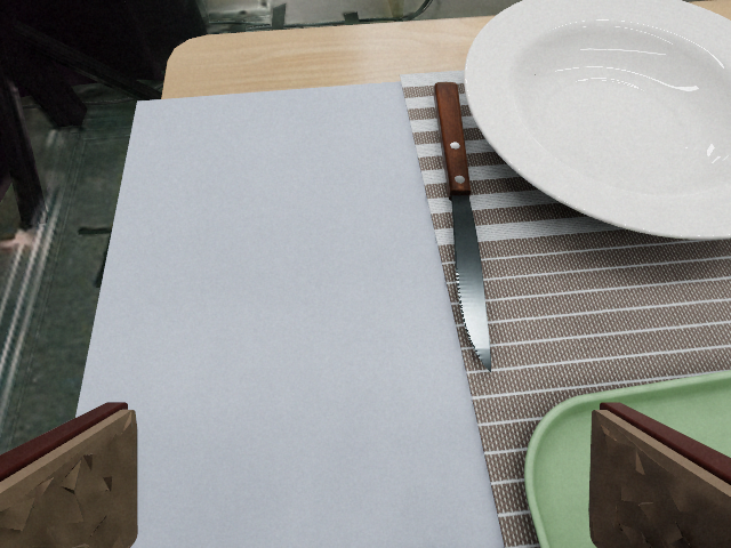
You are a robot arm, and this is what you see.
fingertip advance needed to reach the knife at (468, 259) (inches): 6
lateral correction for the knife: right
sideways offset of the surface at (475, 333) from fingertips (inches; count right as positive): 2
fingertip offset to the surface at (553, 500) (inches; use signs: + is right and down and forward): 3, 3, 4
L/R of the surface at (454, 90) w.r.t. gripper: right
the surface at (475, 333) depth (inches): 8
